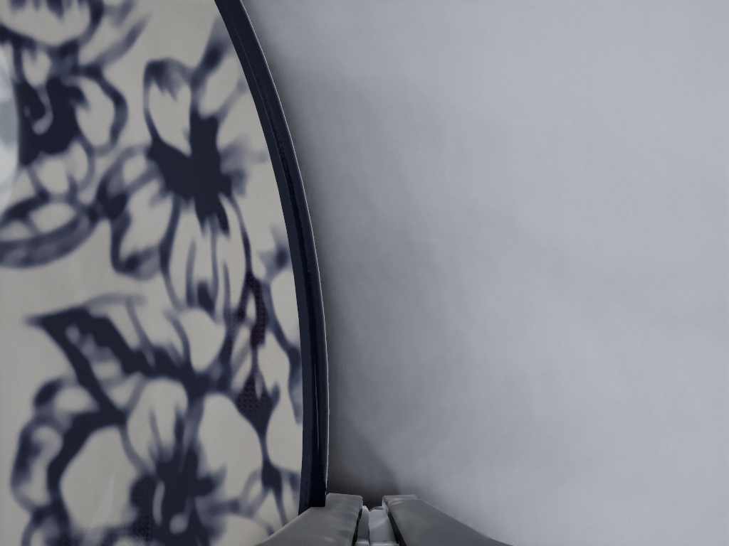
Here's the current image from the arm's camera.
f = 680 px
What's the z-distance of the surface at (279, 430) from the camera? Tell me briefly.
Close to 2.8 inches.
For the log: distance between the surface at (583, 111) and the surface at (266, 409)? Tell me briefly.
About 2.4 inches apart.
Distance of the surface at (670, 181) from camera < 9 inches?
yes
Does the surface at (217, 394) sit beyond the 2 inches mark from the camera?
yes
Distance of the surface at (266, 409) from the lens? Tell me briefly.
Estimated at 2.9 inches.
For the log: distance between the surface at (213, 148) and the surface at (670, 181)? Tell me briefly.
I get 2.4 inches.
